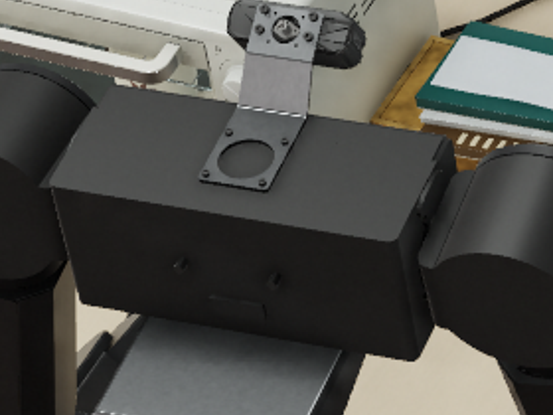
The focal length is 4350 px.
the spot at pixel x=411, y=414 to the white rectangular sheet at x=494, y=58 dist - 1 foot
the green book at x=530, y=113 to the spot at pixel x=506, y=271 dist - 3 feet
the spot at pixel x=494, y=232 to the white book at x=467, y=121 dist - 3 feet
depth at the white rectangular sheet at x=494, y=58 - 12 feet
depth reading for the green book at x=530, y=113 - 12 feet
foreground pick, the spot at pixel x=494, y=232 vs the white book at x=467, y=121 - the spot at pixel x=494, y=232
